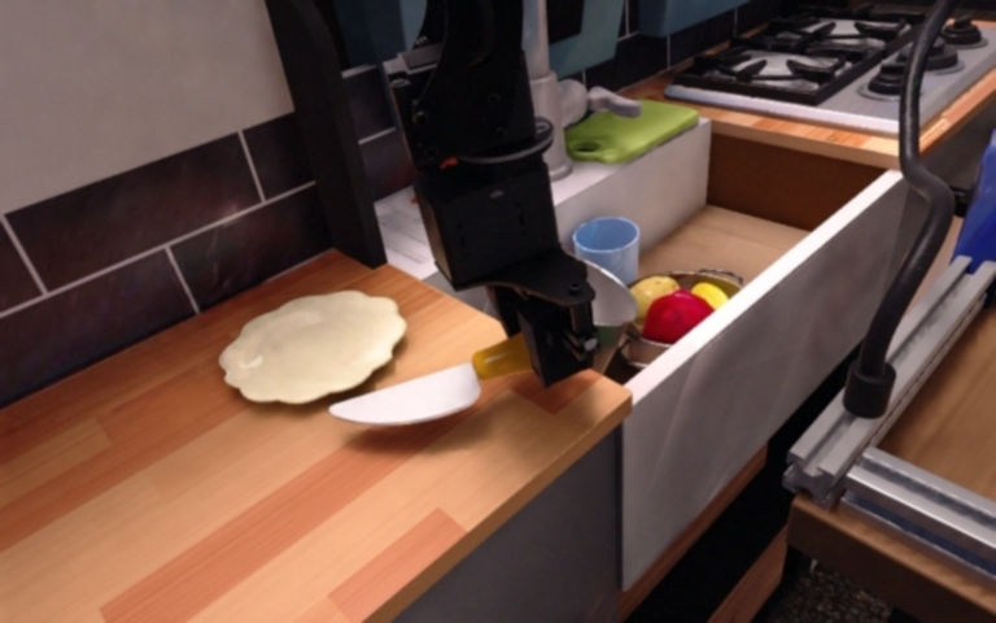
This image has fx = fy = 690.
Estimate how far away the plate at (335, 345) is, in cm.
35.1
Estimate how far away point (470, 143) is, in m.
0.23
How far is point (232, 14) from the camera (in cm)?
37.3
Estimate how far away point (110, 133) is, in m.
0.35
